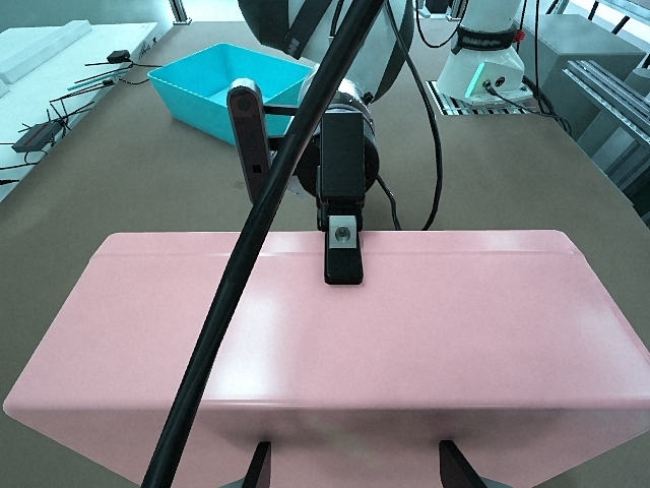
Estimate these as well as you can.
[request] How much more remote from the camera is the spot at pixel (576, 296) than the spot at pixel (108, 417)? [cm] No need to be exact. Say it as you would aloud.
[reply] Three centimetres
[request] The spot at pixel (2, 162) and the spot at pixel (594, 140): which of them is farther from the lens?
[reply] The spot at pixel (594, 140)
[request] For this image, determine the depth of the spot at pixel (498, 108). [cm] No need to be exact. Say it as you would aloud.
[reply] Seventy-one centimetres
[request] What's the distance from my viewpoint to the spot at pixel (84, 190)? [cm] No need to be exact. Say it as you would aloud.
[reply] Fifty-six centimetres
[request] what depth is the spot at pixel (382, 142) at
[cm] No need to be exact. Say it as you would aloud.
[reply] Sixty-five centimetres
